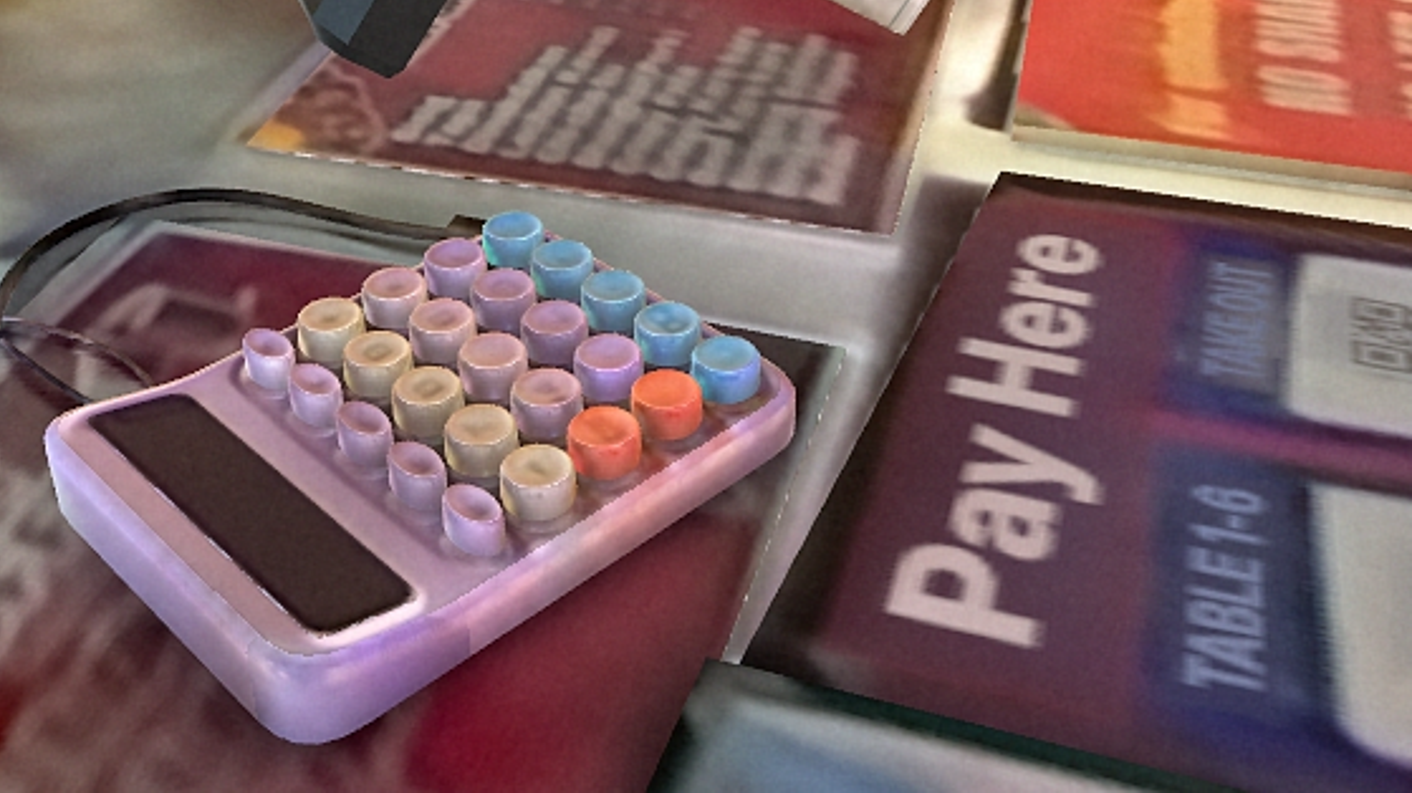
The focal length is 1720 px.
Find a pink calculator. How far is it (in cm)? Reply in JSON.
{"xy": [359, 569], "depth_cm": 35.6}
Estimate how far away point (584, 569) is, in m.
0.371
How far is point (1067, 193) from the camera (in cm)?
50.6
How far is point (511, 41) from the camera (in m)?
0.608
